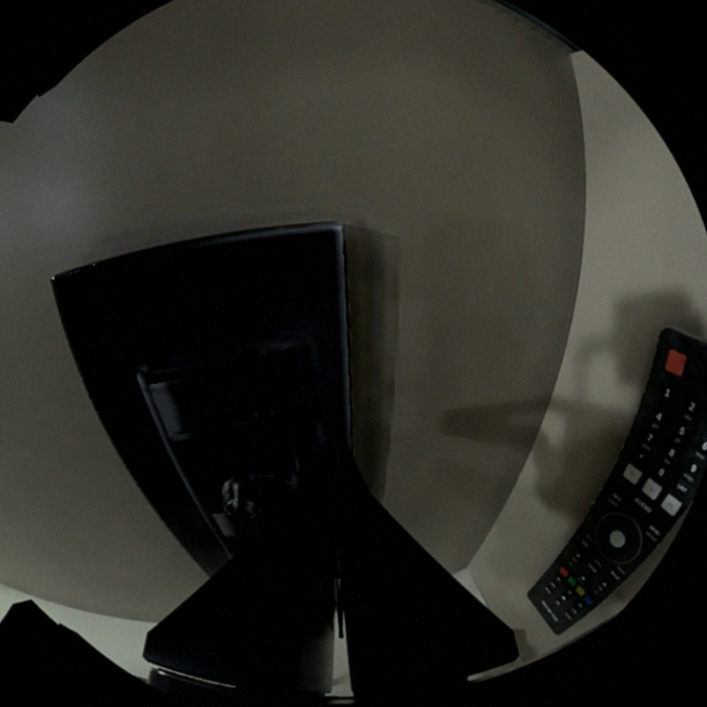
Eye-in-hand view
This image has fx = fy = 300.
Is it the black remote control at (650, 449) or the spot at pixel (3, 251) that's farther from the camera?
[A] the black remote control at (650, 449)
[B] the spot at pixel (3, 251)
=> A
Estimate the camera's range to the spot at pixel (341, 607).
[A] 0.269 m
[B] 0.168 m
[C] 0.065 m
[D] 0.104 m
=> C
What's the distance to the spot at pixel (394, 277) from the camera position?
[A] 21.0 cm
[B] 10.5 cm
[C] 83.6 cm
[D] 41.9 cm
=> B
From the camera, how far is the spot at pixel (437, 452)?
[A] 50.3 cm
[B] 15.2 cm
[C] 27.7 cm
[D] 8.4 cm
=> B
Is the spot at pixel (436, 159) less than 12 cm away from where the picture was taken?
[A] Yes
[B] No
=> A
